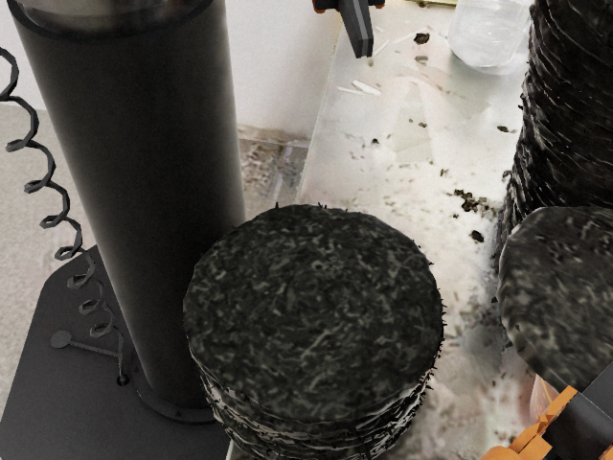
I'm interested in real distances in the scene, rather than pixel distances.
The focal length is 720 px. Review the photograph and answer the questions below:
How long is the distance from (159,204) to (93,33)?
16.9 cm

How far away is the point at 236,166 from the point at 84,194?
0.136 m

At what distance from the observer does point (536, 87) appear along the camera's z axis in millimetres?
594

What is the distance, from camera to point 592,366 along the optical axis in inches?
13.98

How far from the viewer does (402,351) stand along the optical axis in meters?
0.553

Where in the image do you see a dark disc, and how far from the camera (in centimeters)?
[309,340], 55.9 centimeters

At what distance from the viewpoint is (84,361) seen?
98.1 centimetres

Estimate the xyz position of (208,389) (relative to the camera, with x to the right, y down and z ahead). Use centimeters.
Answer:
(-8.0, 13.0, 58.3)

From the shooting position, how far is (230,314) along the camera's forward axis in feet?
1.886

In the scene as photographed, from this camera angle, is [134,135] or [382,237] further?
[382,237]

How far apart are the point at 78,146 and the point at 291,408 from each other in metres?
0.264

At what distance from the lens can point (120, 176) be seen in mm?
581

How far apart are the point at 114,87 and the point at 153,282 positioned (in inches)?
9.63

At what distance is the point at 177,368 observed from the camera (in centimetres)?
83.9

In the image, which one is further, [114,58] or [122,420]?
[122,420]

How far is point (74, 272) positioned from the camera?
1074mm

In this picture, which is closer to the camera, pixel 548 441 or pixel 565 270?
pixel 548 441

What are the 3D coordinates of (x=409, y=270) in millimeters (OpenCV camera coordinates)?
(86, 34, 600)
